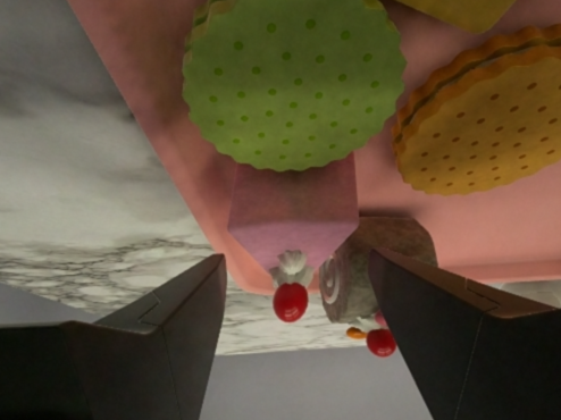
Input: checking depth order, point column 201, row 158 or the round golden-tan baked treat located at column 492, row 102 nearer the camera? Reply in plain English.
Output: The round golden-tan baked treat located at column 492, row 102, it seems.
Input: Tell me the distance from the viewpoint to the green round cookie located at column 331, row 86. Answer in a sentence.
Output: It's roughly 6.8 cm from the lens.
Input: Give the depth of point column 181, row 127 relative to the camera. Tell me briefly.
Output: Estimated at 8.4 cm.
